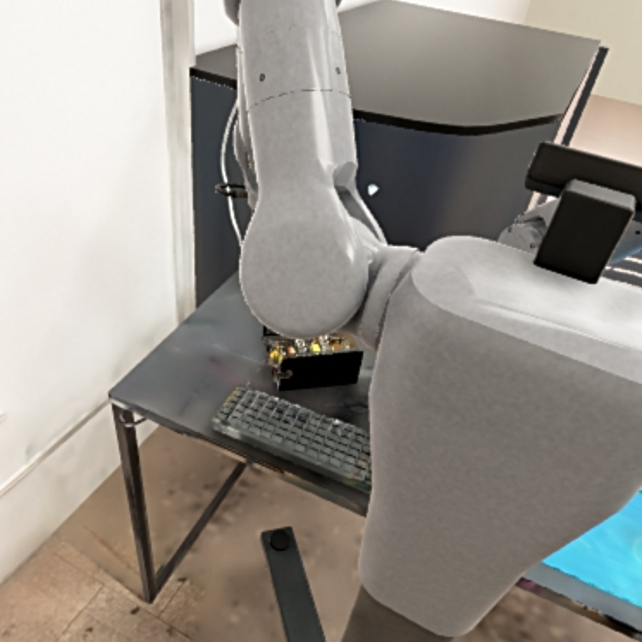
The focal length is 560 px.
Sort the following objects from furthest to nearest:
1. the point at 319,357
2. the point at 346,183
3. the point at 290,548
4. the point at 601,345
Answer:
1. the point at 290,548
2. the point at 319,357
3. the point at 346,183
4. the point at 601,345

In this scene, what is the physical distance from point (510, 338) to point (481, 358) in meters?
0.025

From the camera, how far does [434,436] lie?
0.455 meters

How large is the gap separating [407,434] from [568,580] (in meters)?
0.510

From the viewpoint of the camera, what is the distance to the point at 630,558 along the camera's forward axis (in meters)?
0.834

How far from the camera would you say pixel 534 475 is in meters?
0.428

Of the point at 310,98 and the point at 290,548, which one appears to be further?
the point at 290,548

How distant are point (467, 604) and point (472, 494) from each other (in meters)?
0.171

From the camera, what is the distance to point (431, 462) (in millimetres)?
472

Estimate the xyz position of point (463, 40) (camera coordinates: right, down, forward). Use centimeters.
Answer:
(46.8, -92.0, 190.5)

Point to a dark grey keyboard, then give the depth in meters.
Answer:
(334, 455), 0.888 meters

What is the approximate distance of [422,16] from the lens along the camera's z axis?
217.0 cm

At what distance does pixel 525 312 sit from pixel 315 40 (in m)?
0.277

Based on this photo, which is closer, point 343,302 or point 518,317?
point 518,317

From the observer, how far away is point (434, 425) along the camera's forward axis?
1.473ft

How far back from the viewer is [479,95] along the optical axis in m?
1.409

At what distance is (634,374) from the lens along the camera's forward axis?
36.5cm

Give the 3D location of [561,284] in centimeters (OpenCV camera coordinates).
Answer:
(18.1, -2.6, 43.1)
